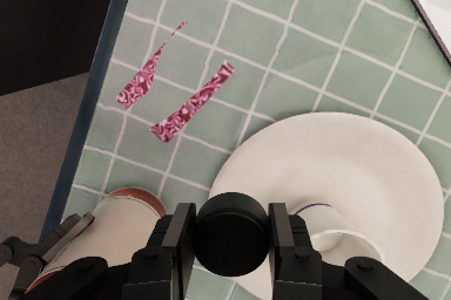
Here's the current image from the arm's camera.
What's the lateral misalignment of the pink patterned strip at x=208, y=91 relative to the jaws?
Best guess: 1.0 inches to the left.

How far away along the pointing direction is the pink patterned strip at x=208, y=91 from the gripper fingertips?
Estimated 7.4 inches.

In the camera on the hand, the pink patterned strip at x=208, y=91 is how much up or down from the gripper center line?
Go 0.9 inches up.

